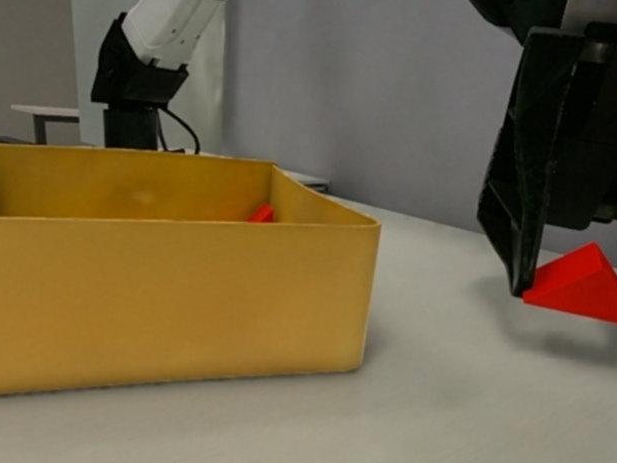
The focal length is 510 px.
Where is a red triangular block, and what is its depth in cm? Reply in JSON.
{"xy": [598, 286], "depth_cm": 21.6}
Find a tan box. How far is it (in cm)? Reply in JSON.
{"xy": [6, 270], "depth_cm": 15.9}
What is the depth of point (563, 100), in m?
0.24
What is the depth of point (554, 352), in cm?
25.2
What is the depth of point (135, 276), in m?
0.17
